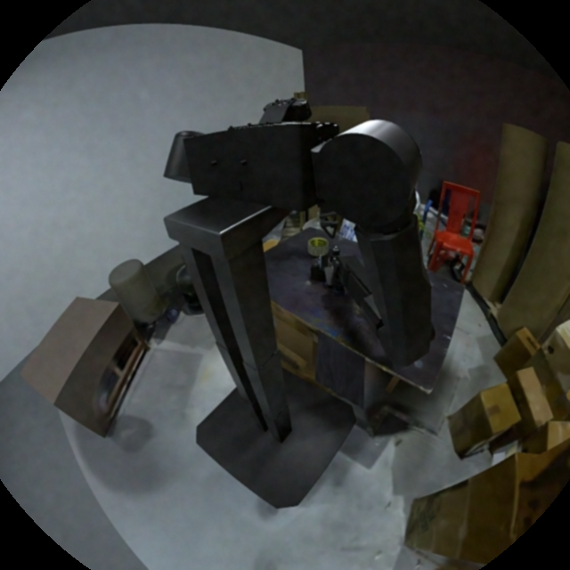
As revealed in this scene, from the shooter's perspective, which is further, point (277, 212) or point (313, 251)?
point (313, 251)

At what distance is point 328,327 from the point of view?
768mm

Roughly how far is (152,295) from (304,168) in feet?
6.234

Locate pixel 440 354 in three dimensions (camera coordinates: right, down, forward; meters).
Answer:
(0.500, 0.222, 0.630)

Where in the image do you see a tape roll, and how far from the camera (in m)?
(321, 248), 1.079 m

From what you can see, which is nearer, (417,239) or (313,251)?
(417,239)

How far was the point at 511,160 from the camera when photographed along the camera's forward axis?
0.980 metres

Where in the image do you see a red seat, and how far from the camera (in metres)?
(451, 237), 1.946 metres

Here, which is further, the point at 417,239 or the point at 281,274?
the point at 281,274

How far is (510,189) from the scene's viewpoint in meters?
1.082

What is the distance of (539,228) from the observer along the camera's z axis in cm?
92.8

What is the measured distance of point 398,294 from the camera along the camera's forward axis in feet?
1.079

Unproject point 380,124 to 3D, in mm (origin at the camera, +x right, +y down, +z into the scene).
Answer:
(119, -199, 231)

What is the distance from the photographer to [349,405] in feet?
3.360

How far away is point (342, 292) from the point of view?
2.628ft

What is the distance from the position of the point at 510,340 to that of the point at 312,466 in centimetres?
157.5

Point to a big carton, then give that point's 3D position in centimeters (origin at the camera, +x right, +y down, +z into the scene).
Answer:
[439,504], at (62.9, 89.4, 51.6)

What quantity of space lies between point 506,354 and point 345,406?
52.93 inches

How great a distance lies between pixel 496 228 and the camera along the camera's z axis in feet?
4.357

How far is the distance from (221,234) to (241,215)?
0.051 m
